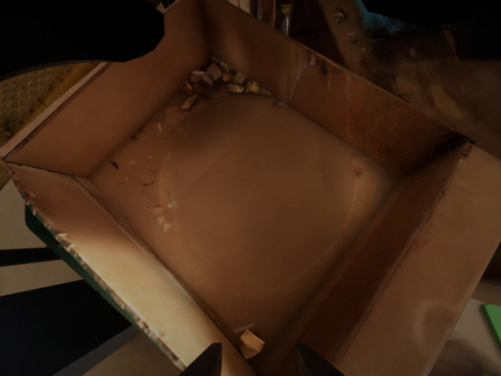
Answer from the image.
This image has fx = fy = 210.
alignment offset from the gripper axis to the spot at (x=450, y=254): 11 cm to the right; 4 cm up
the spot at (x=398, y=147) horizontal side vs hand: right
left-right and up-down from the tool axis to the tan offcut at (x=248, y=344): 1 cm to the left; 5 cm down
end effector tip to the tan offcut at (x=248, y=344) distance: 10 cm
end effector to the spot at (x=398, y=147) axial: 8 cm
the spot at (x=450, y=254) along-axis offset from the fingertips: 3 cm
